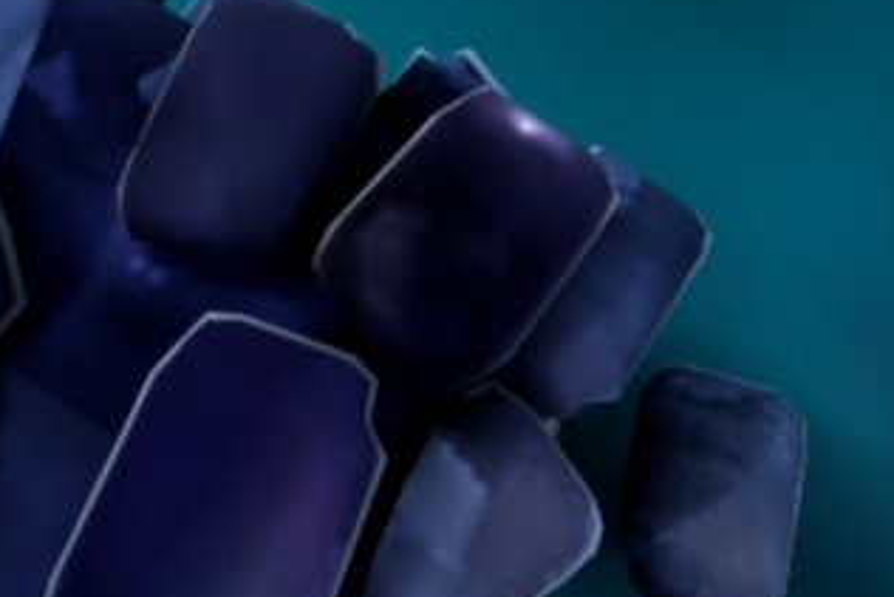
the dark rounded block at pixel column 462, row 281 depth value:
24 centimeters
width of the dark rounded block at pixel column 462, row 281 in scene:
7 centimeters
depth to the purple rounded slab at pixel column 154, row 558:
21 centimeters
